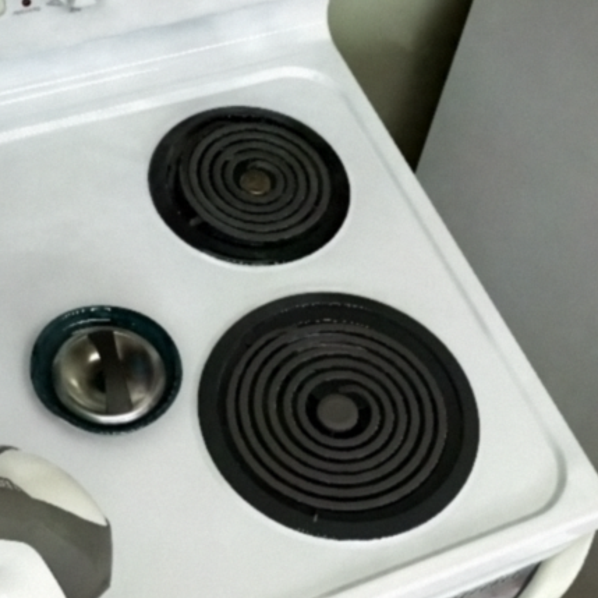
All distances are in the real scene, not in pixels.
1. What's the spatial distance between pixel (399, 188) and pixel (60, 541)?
The distance is about 0.78 m.
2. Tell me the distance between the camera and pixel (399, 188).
Approximately 1.39 m.
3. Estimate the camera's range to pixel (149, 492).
It's about 1.17 m away.
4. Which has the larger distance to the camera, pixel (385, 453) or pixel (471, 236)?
Pixel (471, 236) is farther.
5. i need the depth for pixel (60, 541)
Close to 0.67 m.
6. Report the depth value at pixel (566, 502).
Close to 1.22 m.
